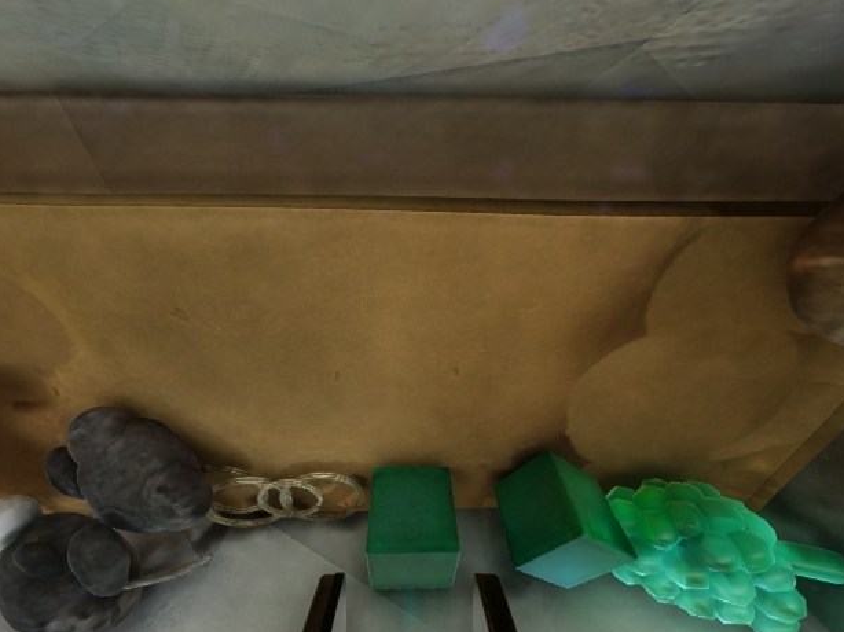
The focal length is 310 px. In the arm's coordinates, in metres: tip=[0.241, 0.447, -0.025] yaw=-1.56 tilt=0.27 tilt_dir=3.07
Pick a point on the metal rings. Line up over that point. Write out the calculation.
Metal rings: pixel (297, 480)
Spot straight below the gripper: (411, 564)
Offset right in the picture ≈ -0.044 m
Offset up in the picture ≈ 0.011 m
Picture right, in the arm's axes = (cos(yaw), sin(yaw)) = (cos(-1.56), sin(-1.56)) = (0.011, -1.000)
Picture up, in the arm's axes = (-sin(yaw), cos(yaw)) = (1.000, 0.011)
Move = offset right × picture right + offset up × picture up = -0.044 × (0.011, -1.000) + 0.011 × (1.000, 0.011) = (0.011, 0.044) m
Goal = tip + move = (0.241, 0.447) + (0.011, 0.044) = (0.252, 0.491) m
Length of the move = √(0.011² + 0.044²) = 0.045 m
Lined up already (within 0.02 m)? 0.045 ≥ 0.02, so no
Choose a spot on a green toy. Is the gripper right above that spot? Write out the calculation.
Green toy: pixel (689, 520)
Spot straight below the gripper: (411, 564)
Offset right in the picture ≈ 0.089 m
Offset up in the picture ≈ 0.014 m
Picture right, in the arm's axes = (cos(yaw), sin(yaw)) = (cos(-1.56), sin(-1.56)) = (0.011, -1.000)
Picture up, in the arm's axes = (-sin(yaw), cos(yaw)) = (1.000, 0.011)
Move = offset right × picture right + offset up × picture up = 0.089 × (0.011, -1.000) + 0.014 × (1.000, 0.011) = (0.015, -0.089) m
Goal = tip + move = (0.241, 0.447) + (0.015, -0.089) = (0.256, 0.358) m
Length of the move = √(0.015² + (-0.089)²) = 0.090 m
Lined up (within 0.02 m)? 0.090 ≥ 0.02, so no
